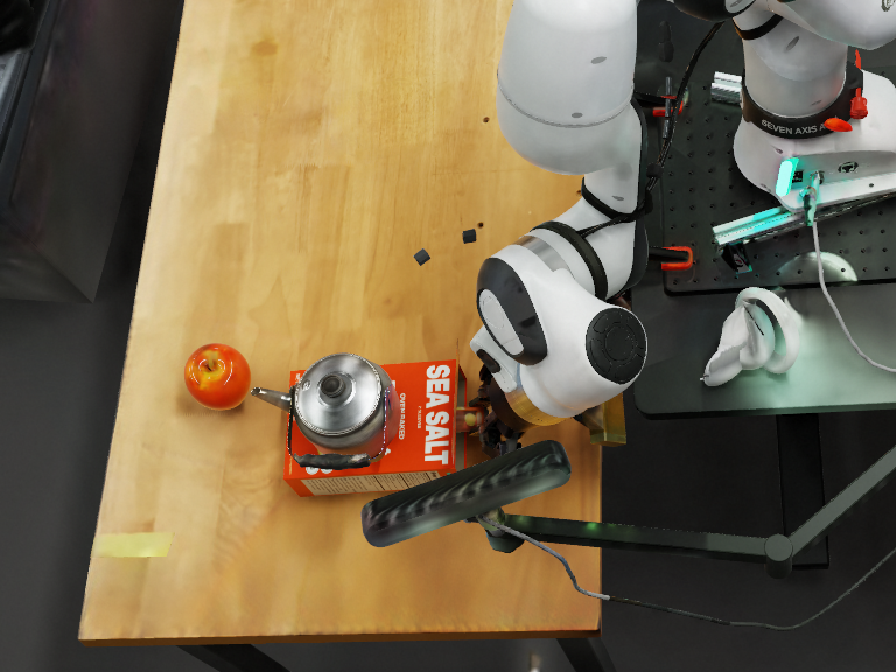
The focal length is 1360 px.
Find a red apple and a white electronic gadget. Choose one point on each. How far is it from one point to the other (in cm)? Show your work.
Red apple: pixel (216, 379), depth ≈ 156.2 cm
White electronic gadget: pixel (744, 331), depth ≈ 154.0 cm
Offset across the image ≈ 60.8 cm
Depth offset = 156.2 − 154.0 = 2.2 cm
Distance = √(offset across the image² + depth offset²) = √(60.8² + 2.2²) = 60.8 cm
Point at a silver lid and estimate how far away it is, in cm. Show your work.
Position in the image: (345, 396)
Edge pixels: (306, 424), (369, 361)
Size in the image = √((369 − 306)² + (424 − 361)²) = 89 px
Real size ≈ 9.6 cm
Distance = focal length × real size / size in the image = 1360 × 9.6 / 89 = 146.7 cm
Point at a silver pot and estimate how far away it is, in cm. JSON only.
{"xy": [380, 429], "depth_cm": 147.8}
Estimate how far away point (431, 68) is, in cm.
181.9
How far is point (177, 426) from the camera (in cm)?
163.2
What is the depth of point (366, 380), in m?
1.472
